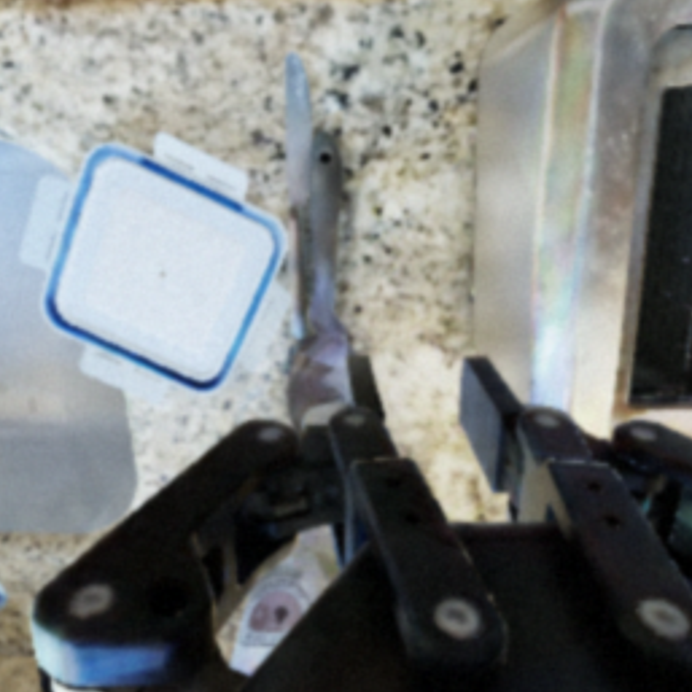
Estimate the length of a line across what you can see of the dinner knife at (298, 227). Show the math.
Real span ~ 21.7 cm
Endpoints: (298, 53), (298, 338)
Apparent span = 338 - 53 = 285 px
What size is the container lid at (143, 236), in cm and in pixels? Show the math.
Real span ~ 21.1 cm
Endpoints: (92, 148), (226, 379)
Apparent span = sqrt((226 - 92)**2 + (379 - 148)**2) = 267 px
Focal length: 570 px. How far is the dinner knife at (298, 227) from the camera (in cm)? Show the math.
Distance = focal length * real span / apparent span = 570 * 21.7 / 285 = 43.4 cm
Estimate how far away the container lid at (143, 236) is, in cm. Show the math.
Distance = focal length * real span / apparent span = 570 * 21.1 / 267 = 45.0 cm
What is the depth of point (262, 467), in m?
0.108
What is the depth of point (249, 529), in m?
0.119
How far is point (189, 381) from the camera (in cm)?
49.1
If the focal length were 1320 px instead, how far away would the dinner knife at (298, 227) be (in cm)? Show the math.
Distance = focal length * real span / apparent span = 1320 * 21.7 / 285 = 100.5 cm
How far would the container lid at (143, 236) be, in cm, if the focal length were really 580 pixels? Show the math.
Distance = focal length * real span / apparent span = 580 * 21.1 / 267 = 45.8 cm
